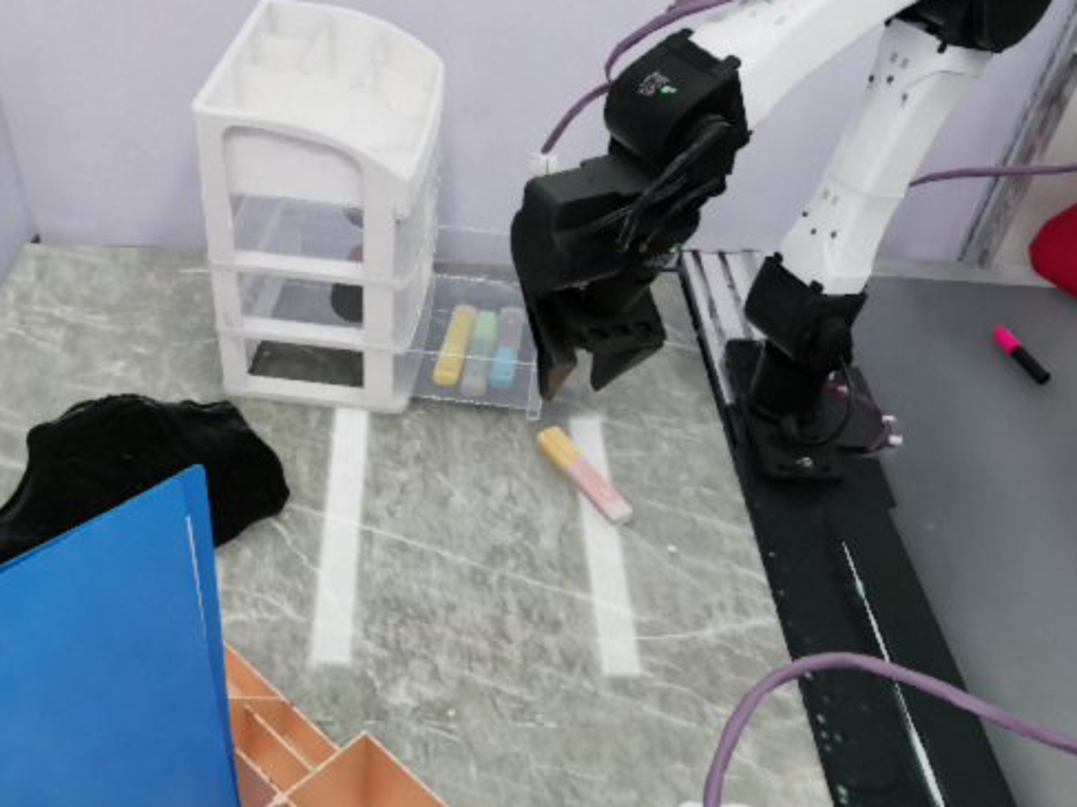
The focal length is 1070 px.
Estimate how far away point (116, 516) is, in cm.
41.6
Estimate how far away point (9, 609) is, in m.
0.401
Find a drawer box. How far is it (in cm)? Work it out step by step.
Location: (273, 228)
Endpoints: (340, 6), (382, 413)
Size in pixels = √((382 - 340)² + (413 - 6)²) = 409 px
True size ≈ 36.1 cm
Distance = focal length · true size / size in pixels = 1070 · 36.1 / 409 = 94.4 cm
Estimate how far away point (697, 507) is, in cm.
91.0
